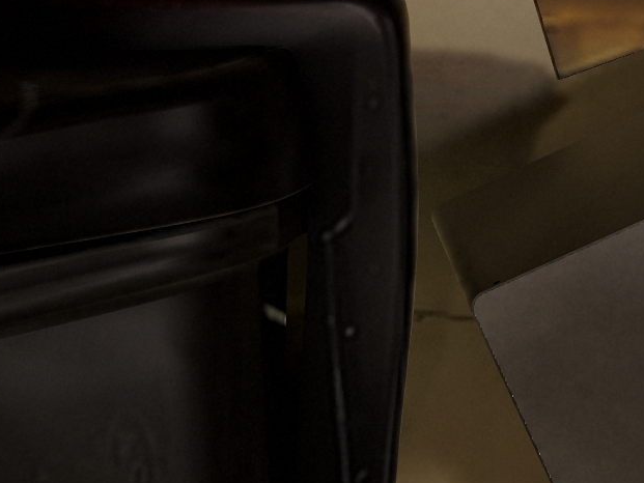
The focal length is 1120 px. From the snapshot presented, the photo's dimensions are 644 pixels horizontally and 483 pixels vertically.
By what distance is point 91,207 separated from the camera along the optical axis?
333mm

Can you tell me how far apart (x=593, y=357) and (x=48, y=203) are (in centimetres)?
49.9

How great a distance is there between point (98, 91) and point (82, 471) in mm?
124

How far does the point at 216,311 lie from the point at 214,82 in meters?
0.080

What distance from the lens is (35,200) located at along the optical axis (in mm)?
324

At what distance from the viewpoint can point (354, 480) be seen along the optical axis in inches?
17.29

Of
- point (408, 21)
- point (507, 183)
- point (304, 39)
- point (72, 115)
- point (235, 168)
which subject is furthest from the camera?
point (507, 183)

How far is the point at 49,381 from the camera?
350 millimetres

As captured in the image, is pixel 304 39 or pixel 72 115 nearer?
pixel 72 115

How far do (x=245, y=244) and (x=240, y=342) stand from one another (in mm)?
38

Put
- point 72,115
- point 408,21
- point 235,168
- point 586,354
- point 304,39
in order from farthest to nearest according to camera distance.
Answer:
point 586,354 → point 408,21 → point 304,39 → point 235,168 → point 72,115

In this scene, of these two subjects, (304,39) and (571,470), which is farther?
(571,470)

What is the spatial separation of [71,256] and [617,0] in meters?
0.179

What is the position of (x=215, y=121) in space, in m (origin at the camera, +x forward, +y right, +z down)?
(0.345, -0.033, -0.037)

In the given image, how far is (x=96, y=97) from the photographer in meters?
0.326

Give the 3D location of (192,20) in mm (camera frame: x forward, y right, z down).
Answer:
(374, -43, -74)

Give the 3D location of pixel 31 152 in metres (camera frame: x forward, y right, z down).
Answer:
(0.319, -0.083, -0.025)

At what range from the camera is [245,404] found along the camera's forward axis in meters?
0.397

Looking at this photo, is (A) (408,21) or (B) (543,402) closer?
(A) (408,21)

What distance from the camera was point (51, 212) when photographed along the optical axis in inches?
12.91

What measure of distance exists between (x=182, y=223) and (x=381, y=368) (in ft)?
0.378

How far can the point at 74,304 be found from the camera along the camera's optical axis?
0.343 meters

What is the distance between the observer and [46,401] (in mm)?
352
